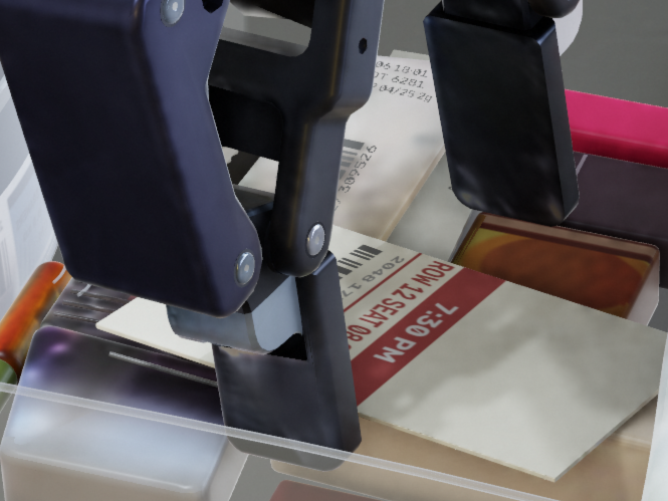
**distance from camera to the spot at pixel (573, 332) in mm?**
Around 631 millimetres.

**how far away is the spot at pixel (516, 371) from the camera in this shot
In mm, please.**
Its depth is about 618 millimetres.

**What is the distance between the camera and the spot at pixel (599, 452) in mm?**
I'd estimate 610 millimetres.

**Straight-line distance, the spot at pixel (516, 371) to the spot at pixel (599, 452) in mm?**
I get 20 millimetres.

